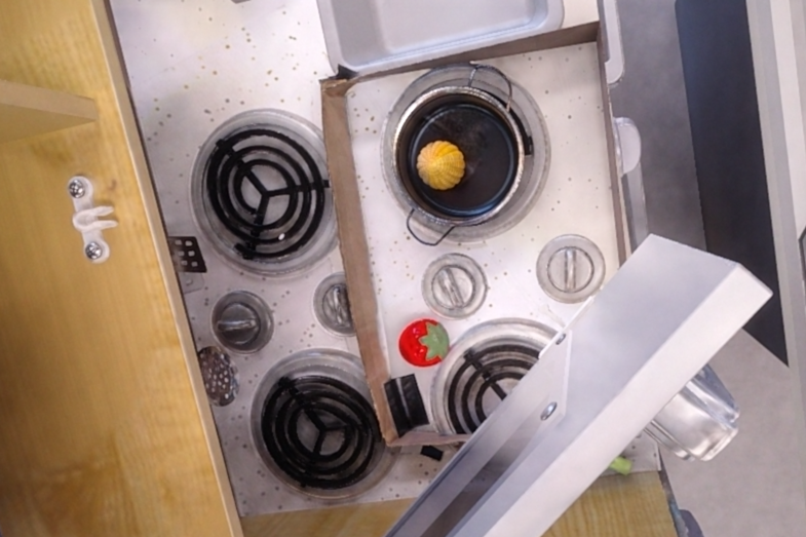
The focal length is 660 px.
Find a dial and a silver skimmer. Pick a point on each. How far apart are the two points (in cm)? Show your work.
Dial: pixel (563, 272), depth ≈ 51.5 cm
Silver skimmer: pixel (222, 357), depth ≈ 50.3 cm
Gap across the image ≈ 27.0 cm
Depth gap = 51.5 - 50.3 = 1.2 cm
Straight-line distance = √(gap across the image² + depth gap²) = √(27.0² + 1.2²) = 27.0 cm
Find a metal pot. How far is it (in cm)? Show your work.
Position in the image: (435, 118)
Edge pixels: (426, 94), (491, 216)
Span in the image = √((491 - 426)² + (216 - 94)²) = 138 px
Physical span ≈ 9.7 cm
Distance from the camera = focal length · physical span / span in the image = 660 · 9.7 / 138 = 46.4 cm
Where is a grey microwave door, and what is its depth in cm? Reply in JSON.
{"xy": [578, 406], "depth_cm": 15.0}
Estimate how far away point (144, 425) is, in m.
0.328
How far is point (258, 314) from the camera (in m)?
0.558
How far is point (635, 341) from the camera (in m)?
0.149
